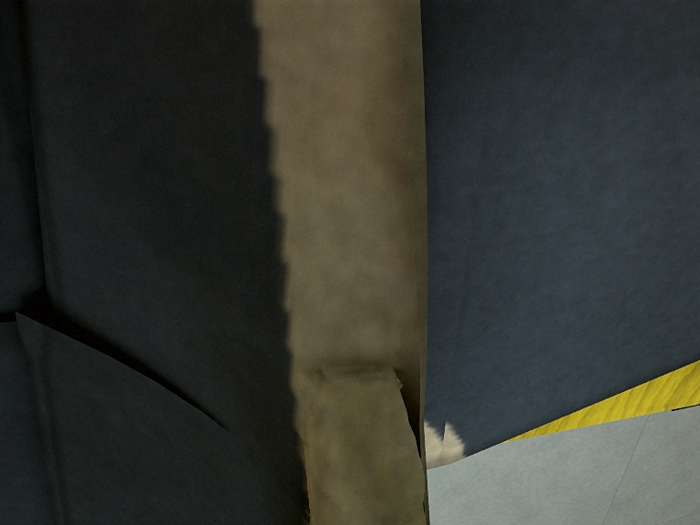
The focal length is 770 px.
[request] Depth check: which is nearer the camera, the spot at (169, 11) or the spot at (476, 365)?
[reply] It looks like the spot at (169, 11) is nearer.
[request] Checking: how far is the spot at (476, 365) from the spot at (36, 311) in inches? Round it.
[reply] Just about 4 inches.
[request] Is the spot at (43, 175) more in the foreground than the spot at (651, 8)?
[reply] yes
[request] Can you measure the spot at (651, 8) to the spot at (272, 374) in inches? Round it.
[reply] Straight line: 3 inches.
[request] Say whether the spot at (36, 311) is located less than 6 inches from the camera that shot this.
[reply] yes
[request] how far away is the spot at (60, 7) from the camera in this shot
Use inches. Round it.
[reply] About 3 inches from the camera.
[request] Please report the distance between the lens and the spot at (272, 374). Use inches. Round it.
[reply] Looks like 3 inches.
